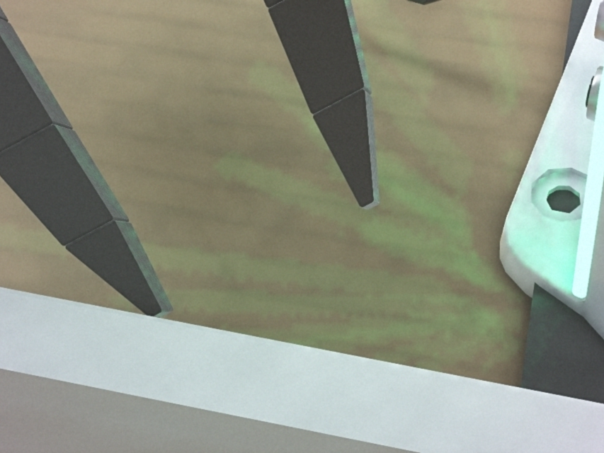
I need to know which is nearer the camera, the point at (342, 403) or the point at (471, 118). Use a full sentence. For the point at (342, 403) versus the point at (471, 118), closer to the camera is the point at (342, 403).
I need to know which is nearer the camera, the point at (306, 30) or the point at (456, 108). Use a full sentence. For the point at (306, 30) versus the point at (456, 108), closer to the camera is the point at (306, 30).
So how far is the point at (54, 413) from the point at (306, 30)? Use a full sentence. Measured in 3D, the distance from the point at (54, 413) to the point at (306, 30) is 0.094 m.
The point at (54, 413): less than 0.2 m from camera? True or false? false
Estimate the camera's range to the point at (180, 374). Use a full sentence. From the lens, the point at (180, 374) is about 0.363 m away.
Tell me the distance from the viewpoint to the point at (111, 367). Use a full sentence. The point at (111, 367) is at a depth of 0.365 m.
